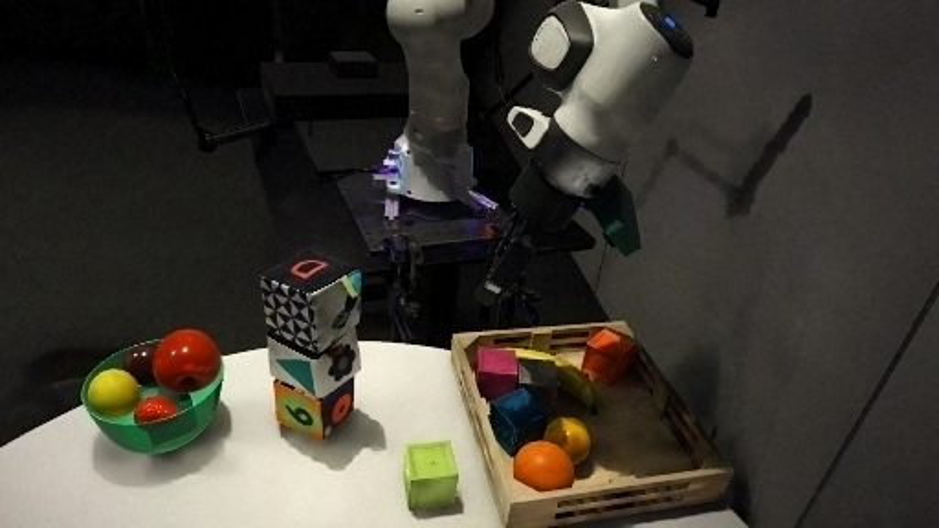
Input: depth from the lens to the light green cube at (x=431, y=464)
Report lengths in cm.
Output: 69.1 centimeters
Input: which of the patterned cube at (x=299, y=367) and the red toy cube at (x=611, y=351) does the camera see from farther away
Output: the red toy cube
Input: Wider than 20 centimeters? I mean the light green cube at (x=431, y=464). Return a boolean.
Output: false
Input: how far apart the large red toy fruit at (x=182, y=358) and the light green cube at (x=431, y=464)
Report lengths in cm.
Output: 31.4 centimeters
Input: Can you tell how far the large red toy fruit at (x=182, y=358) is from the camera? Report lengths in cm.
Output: 69.9 centimeters
